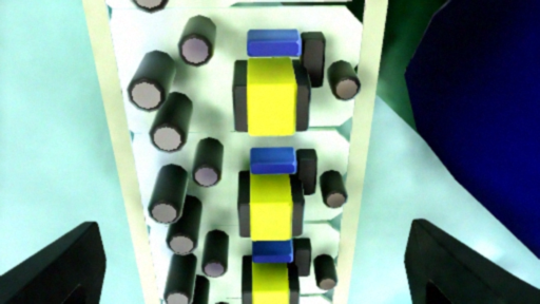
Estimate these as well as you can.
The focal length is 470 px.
- How far ahead of the fingertips, in the direction they point, is the spot at x=495, y=98?
- ~1.2 cm.
- The spot at x=159, y=32 — how far ahead of the fingertips along the approach axis?
- ~1.4 cm.
- For alignment with the spot at x=301, y=273, would you move the gripper left or right?
- Right.
- need to line the fingers up with the spot at x=495, y=98, which way, left or right?
- Right.
- What's the remaining forward stroke to the spot at x=301, y=273?
- ~1.0 cm.
